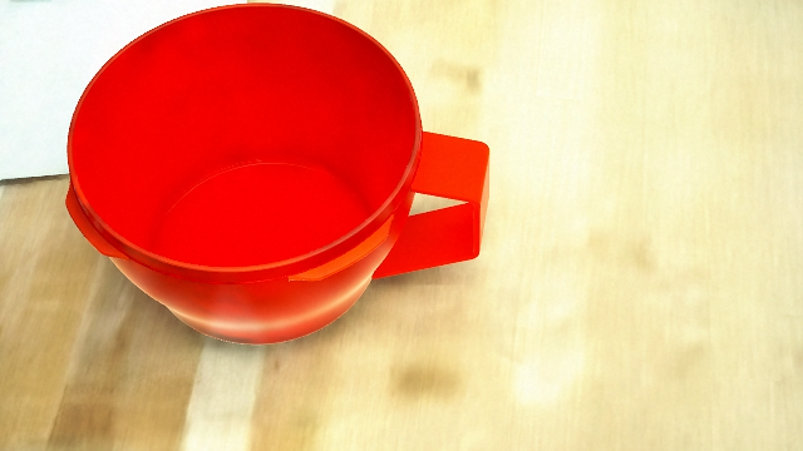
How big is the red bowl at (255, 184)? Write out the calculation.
Actual size ~ 14.3 cm
Edge pixels: (130, 42), (376, 278)
Size in pixels = sqrt((376 - 130)**2 + (278 - 42)**2) = 341 px
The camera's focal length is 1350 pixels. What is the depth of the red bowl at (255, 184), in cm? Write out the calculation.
Distance = focal length * actual size / size in pixels = 1350 * 14.3 / 341 = 56.6 cm
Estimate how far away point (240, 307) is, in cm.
50.3
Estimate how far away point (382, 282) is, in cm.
57.7
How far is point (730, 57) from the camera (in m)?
0.653
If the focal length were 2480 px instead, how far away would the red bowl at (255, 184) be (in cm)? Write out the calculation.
Distance = focal length * actual size / size in pixels = 2480 * 14.3 / 341 = 104.0 cm
